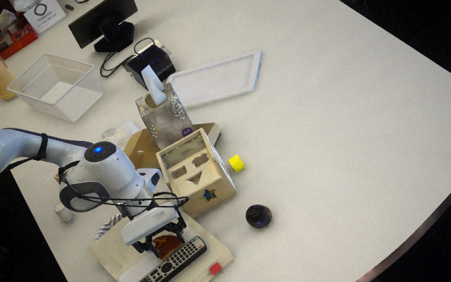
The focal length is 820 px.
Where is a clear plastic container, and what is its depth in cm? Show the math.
Location: (53, 76)
Endpoints: (47, 113), (66, 57)
Size in pixels = √((66 − 47)² + (113 − 57)²) = 59 px
Actual size ≈ 20.6 cm
Depth = focal length × actual size ÷ size in pixels = 820 × 20.6 ÷ 59 = 286.3 cm
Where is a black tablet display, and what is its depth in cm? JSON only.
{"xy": [119, 39], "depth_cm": 299.9}
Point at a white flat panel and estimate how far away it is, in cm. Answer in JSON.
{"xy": [190, 83], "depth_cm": 258.5}
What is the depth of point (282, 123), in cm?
223.8
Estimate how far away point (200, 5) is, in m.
2.96
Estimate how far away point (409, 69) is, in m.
2.16
